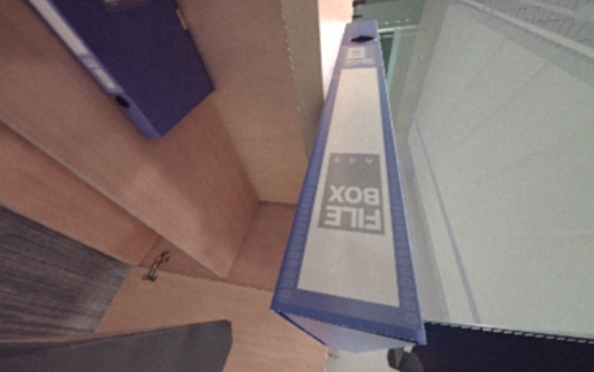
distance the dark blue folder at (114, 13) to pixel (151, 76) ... 9.3 cm.
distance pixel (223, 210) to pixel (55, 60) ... 48.9 cm.
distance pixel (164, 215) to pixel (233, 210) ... 28.7 cm.
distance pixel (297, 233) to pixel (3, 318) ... 101.7 cm.
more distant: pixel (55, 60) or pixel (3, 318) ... Pixel (3, 318).
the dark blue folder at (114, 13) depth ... 33.6 cm.
